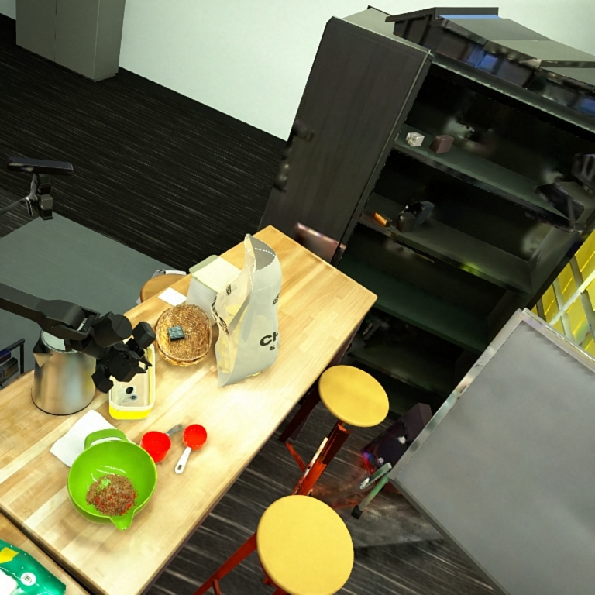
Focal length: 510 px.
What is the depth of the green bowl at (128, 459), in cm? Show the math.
Actual size: about 19.1 cm
Edge pixels: (91, 521), (130, 442)
Apparent size = sqrt((130 - 91)^2 + (521 - 442)^2) = 88 px
Distance = focal length * actual size / apparent size = 510 * 19.1 / 88 = 110.7 cm
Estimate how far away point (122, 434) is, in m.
1.206
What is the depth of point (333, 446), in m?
2.031
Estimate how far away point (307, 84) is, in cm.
211.0
